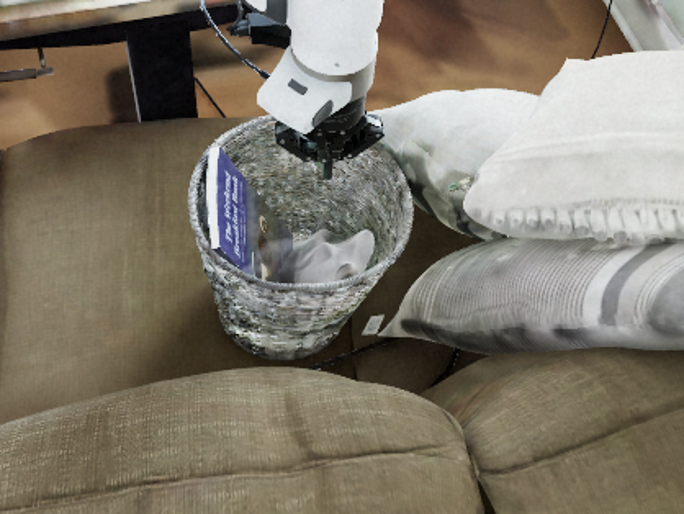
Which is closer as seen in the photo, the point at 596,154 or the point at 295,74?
the point at 295,74

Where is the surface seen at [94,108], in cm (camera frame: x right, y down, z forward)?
(-61.1, -36.5, 218.7)

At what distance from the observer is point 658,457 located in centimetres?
79.2

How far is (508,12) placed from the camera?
2.511m

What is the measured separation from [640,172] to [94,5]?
830 mm

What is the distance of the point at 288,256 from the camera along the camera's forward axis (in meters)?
1.259

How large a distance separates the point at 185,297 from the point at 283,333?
0.211 meters

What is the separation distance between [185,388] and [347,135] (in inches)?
13.29

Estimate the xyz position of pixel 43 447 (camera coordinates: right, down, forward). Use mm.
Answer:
(-264, 169, 794)

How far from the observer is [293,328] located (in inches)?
45.57

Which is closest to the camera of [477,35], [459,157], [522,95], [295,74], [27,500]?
[27,500]

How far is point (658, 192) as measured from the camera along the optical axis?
3.010 feet

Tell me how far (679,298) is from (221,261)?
1.673 ft

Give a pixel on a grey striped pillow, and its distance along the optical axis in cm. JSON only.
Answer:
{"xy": [478, 303], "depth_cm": 107.6}

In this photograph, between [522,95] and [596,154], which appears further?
[522,95]

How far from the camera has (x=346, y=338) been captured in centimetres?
132.1

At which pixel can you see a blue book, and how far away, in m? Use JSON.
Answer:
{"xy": [252, 236], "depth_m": 1.150}

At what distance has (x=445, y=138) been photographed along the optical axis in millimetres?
1144

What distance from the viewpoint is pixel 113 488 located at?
0.767 metres
